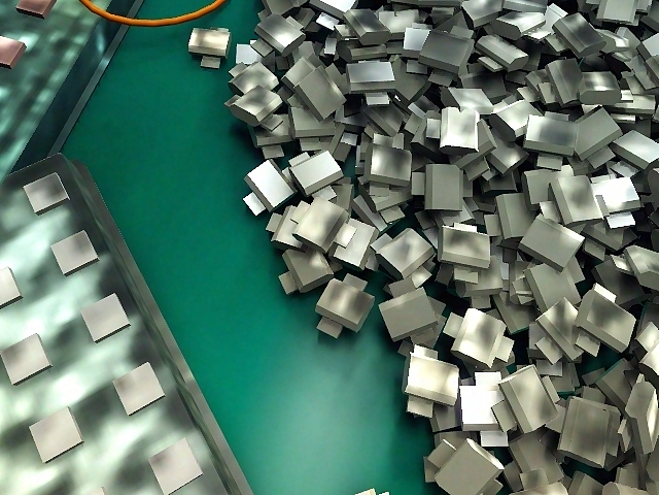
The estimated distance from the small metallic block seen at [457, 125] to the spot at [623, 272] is 4.7 centimeters.
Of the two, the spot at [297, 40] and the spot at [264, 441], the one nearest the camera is the spot at [264, 441].
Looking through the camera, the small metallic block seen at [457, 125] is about 12.7 centimeters away.
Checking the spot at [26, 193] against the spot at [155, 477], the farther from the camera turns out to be the spot at [26, 193].
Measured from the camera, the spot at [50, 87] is 14.3 centimeters away.
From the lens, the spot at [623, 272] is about 12.3 centimeters away.
